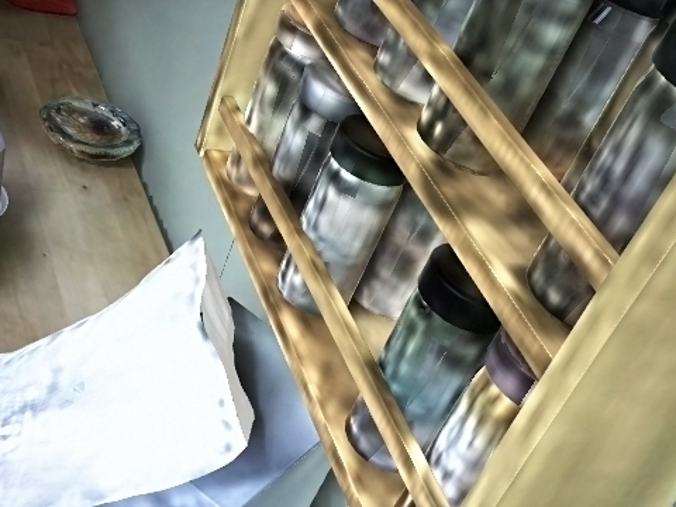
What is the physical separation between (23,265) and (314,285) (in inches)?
15.33

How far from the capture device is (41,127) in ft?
3.027

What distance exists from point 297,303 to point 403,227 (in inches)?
2.55

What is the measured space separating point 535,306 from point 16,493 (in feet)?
0.886

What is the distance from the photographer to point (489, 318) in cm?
37.8

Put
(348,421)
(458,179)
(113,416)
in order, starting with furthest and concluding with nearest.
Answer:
(113,416)
(348,421)
(458,179)

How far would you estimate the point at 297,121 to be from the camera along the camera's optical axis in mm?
490

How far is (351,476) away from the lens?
41.9 centimetres

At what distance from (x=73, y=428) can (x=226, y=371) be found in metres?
0.082

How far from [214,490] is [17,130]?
530 mm

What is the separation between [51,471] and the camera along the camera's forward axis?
0.470 metres

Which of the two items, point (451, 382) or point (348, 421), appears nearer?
point (451, 382)

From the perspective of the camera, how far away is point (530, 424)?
315mm

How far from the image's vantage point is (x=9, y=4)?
1.086m

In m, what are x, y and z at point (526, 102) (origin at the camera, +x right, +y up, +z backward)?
(0.071, 0.057, -0.374)

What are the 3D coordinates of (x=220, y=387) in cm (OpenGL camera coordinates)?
(-5.7, -6.5, -48.1)

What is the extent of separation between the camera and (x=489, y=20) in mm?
360

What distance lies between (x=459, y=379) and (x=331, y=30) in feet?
0.563

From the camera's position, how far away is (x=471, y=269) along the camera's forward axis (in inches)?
13.72

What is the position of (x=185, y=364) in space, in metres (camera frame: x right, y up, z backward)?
(-0.076, -0.055, -0.489)

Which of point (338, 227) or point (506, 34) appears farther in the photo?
point (338, 227)

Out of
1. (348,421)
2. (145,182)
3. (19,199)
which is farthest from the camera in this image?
(145,182)

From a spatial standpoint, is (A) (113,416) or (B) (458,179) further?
(A) (113,416)
